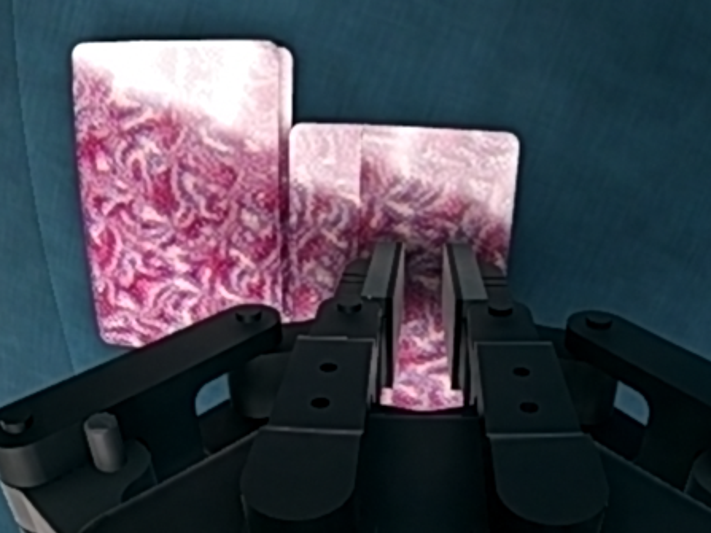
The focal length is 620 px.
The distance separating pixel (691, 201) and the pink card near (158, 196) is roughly 0.143 metres.
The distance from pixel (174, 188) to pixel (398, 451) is 0.103 metres.
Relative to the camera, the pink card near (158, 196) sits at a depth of 0.157 metres.
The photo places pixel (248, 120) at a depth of 0.148 metres.
